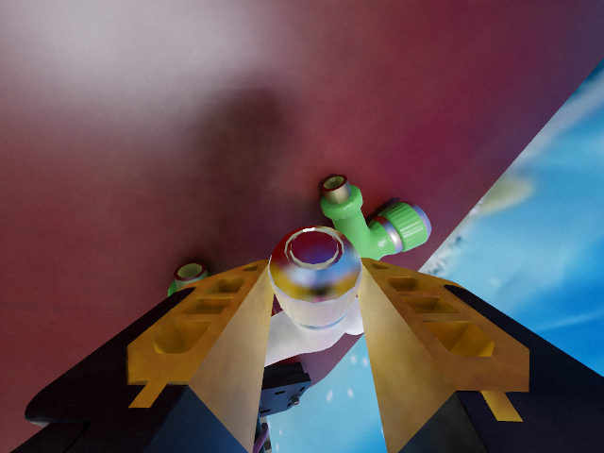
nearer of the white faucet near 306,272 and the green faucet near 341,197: the white faucet
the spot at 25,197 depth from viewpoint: 9cm
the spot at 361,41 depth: 11cm
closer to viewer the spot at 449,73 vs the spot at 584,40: the spot at 449,73
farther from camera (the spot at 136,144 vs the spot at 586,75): the spot at 586,75
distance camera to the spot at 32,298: 11cm
